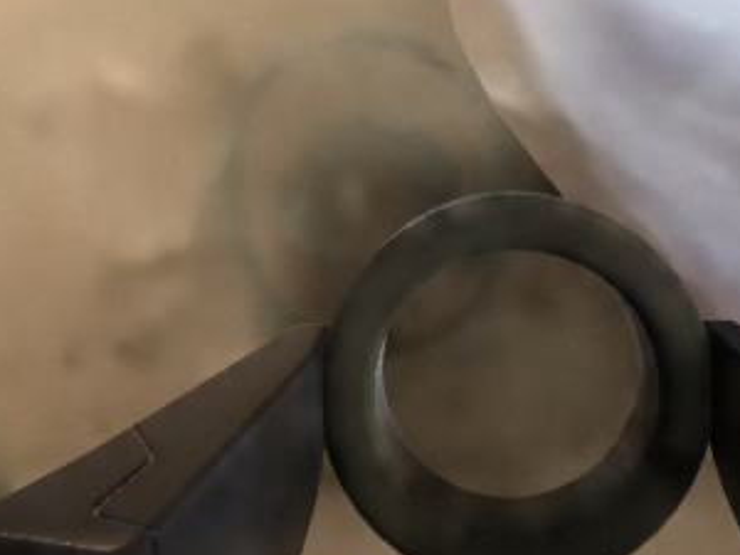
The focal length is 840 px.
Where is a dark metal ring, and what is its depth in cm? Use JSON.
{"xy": [408, 499], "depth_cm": 10.3}
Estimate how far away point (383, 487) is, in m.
0.103
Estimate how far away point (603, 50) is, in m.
0.108
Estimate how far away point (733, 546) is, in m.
0.162
